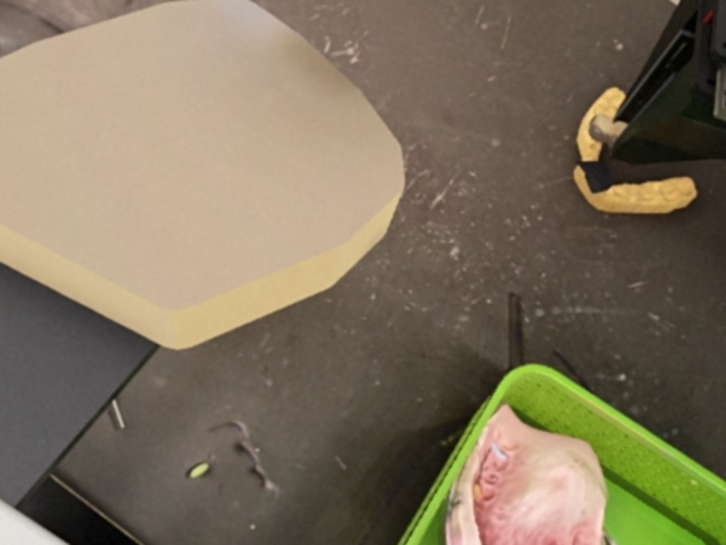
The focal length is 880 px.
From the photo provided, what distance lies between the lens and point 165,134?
19.7 cm

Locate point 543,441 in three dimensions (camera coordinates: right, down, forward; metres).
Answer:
(0.073, 0.068, 0.345)

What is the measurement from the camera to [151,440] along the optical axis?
348 mm

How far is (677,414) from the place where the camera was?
1.265 feet

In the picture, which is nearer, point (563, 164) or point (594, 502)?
point (594, 502)

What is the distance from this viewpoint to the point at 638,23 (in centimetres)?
47.7

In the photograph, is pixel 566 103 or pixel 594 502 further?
pixel 566 103

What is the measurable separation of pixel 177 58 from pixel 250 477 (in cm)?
19.1

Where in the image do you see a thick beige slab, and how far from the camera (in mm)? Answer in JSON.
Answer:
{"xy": [140, 171], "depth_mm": 192}

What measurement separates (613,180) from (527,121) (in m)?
0.053

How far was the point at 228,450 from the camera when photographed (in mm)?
351

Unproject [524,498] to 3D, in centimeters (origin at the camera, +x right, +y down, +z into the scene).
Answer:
(6.2, 8.6, 32.8)

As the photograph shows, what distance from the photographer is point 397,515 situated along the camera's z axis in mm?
349

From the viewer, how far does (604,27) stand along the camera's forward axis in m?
0.471

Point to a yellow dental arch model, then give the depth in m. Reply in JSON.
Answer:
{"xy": [667, 198], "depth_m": 0.419}

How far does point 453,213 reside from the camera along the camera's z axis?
1.342ft

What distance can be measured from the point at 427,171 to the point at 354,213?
225 millimetres

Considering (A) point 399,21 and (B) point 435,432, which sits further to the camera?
(A) point 399,21
